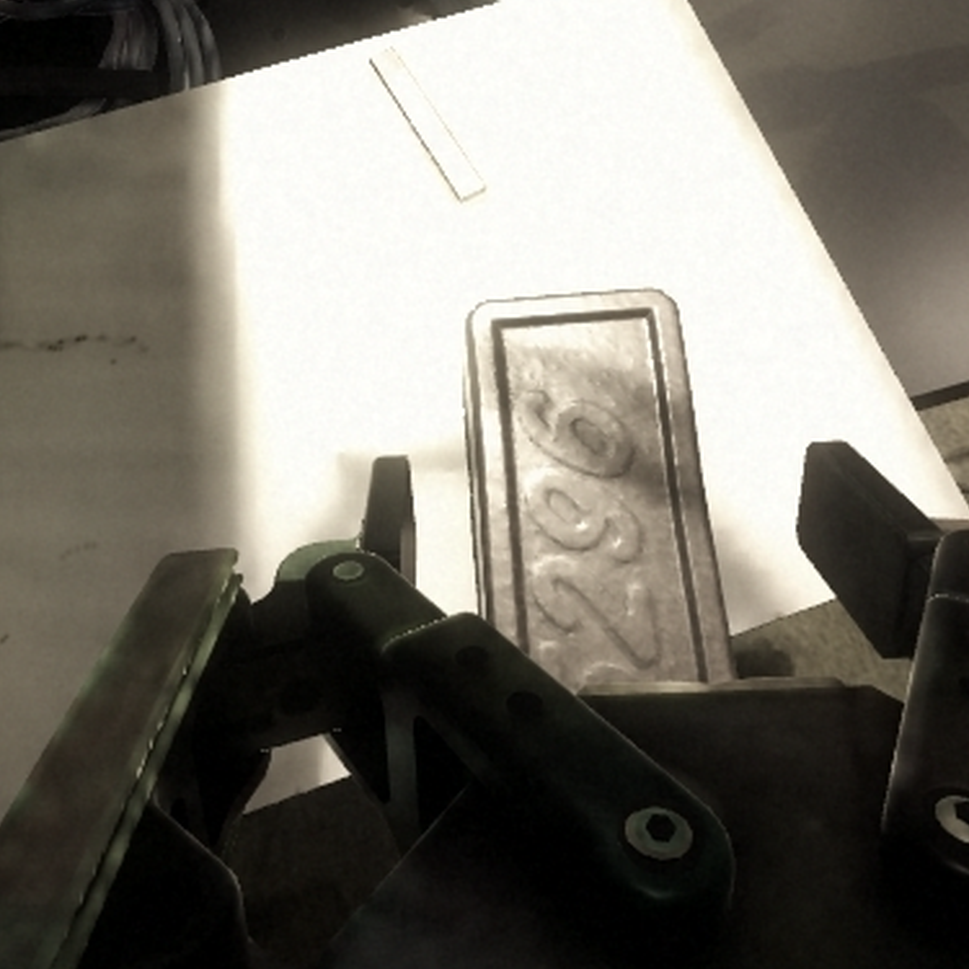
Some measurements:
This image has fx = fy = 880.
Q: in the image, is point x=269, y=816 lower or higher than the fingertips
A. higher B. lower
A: B
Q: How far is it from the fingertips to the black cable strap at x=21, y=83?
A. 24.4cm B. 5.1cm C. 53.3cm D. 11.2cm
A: A
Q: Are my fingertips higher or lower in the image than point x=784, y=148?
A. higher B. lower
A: B
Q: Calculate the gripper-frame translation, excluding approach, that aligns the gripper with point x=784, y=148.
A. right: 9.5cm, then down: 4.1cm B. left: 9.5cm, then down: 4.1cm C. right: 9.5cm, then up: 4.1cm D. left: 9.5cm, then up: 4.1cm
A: C
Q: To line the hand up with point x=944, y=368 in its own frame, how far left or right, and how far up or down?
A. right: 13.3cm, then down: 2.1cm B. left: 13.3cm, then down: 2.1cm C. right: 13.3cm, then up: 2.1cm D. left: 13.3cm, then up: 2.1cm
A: A
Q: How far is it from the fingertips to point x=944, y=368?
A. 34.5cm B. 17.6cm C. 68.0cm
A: B
